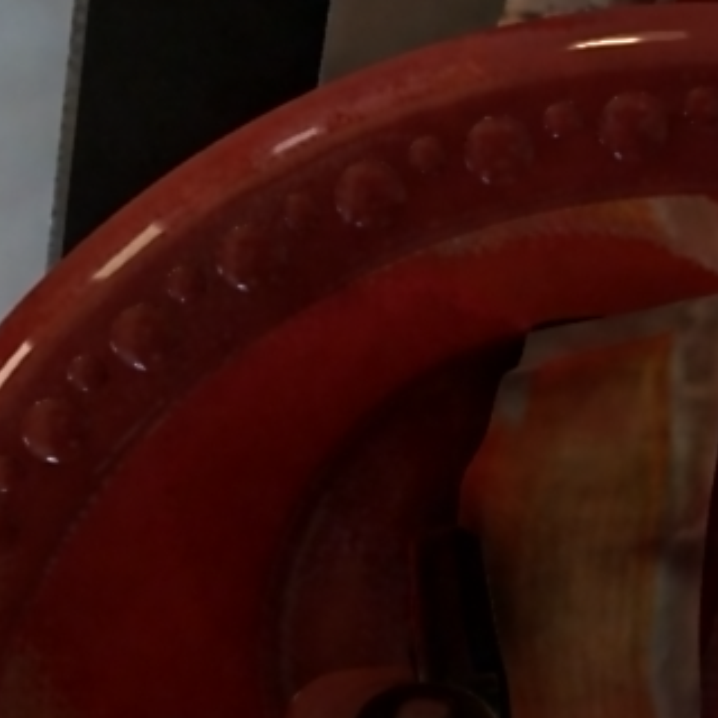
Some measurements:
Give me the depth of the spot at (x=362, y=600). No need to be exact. ~0.18 m
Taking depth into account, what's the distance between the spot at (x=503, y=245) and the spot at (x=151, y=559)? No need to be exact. ~0.05 m
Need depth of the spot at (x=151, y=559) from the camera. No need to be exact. ~0.14 m
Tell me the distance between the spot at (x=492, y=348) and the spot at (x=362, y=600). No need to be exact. ~0.03 m
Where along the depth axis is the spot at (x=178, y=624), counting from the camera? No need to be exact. ~0.16 m
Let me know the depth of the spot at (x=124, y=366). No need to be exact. ~0.12 m
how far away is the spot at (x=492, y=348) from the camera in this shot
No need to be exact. ~0.17 m
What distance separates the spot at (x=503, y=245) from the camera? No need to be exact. ~0.12 m
